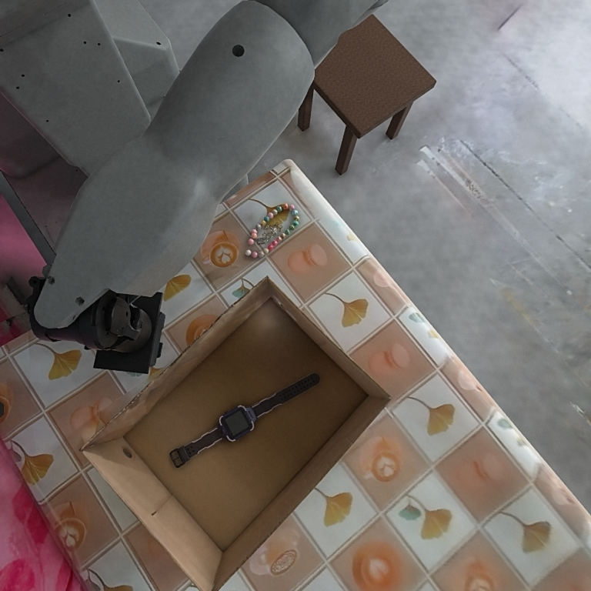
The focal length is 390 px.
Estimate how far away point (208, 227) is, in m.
0.399
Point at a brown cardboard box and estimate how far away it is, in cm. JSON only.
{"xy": [293, 439], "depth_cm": 58.6}
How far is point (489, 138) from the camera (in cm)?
127.6
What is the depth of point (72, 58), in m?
0.597
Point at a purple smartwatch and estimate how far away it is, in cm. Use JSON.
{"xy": [244, 419], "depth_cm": 57.5}
